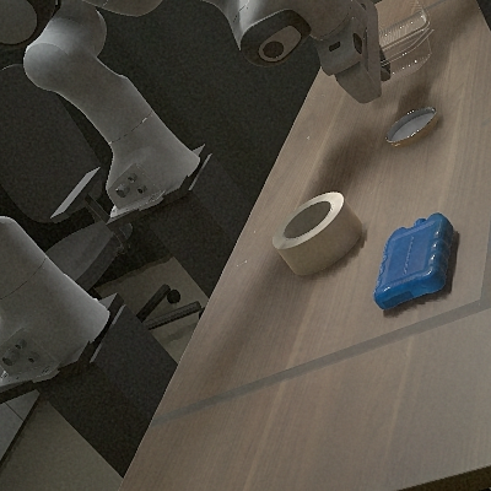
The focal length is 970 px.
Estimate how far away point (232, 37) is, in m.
3.542
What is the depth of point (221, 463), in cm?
106.0
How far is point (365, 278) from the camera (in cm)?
120.0
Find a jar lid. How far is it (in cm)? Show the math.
Location: (429, 117)
Edge pixels: (390, 142), (435, 112)
Span in the image = √((435 - 390)² + (142 - 112)²) = 54 px
Real span ≈ 8.2 cm
Depth = focal length × real span / span in the image = 970 × 8.2 / 54 = 147.3 cm
